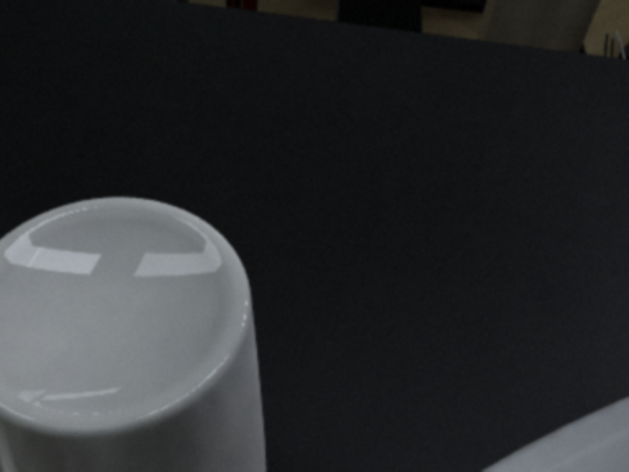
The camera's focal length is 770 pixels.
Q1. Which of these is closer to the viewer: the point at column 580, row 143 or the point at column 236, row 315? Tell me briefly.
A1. The point at column 236, row 315.

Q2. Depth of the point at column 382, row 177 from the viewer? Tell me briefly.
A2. Maybe 39.9 centimeters.

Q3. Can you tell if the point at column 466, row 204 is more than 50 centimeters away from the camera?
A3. no

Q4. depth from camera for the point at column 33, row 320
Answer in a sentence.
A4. It's 18.1 centimeters away.

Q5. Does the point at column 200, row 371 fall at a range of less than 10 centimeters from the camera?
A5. no

